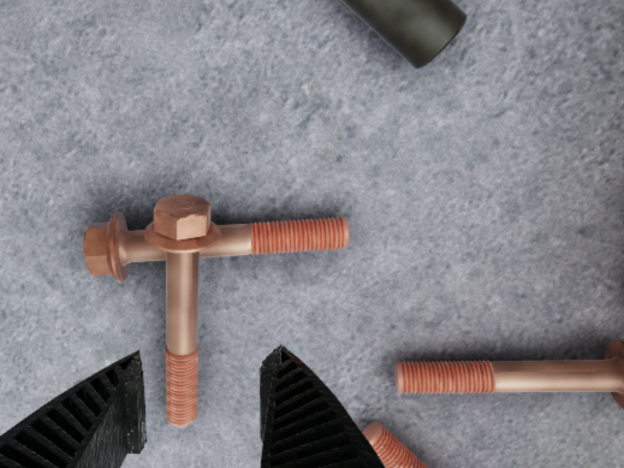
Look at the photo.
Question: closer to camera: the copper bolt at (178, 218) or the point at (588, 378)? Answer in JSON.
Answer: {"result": "copper bolt at (178, 218)"}

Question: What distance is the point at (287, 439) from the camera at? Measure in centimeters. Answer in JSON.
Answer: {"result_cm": 9.3}

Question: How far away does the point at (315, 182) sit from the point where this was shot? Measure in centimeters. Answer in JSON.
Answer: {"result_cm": 16.0}

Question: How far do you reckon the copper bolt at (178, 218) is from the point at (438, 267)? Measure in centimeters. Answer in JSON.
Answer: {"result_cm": 8.1}

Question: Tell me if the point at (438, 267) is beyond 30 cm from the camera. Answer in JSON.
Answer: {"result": false}

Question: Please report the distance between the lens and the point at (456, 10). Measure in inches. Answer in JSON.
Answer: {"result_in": 5.3}

